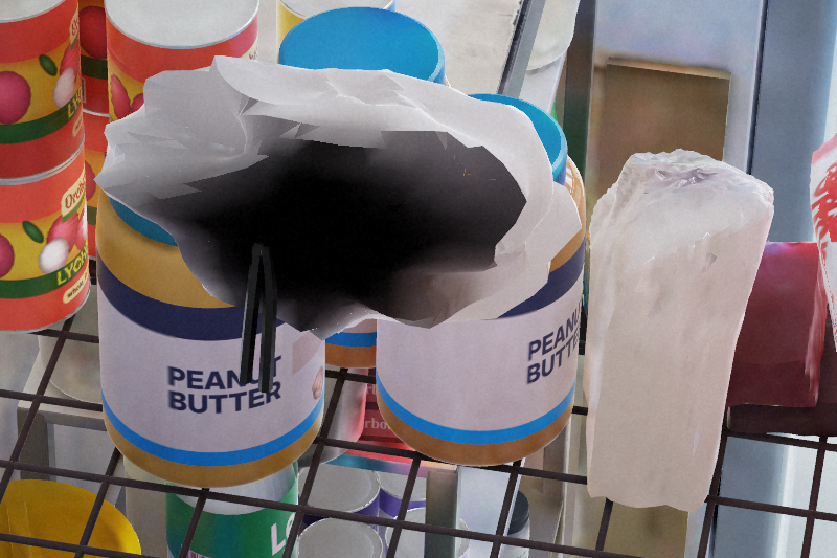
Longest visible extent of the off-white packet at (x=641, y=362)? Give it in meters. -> 0.21 m
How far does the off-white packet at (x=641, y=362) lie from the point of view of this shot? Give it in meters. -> 2.00 m
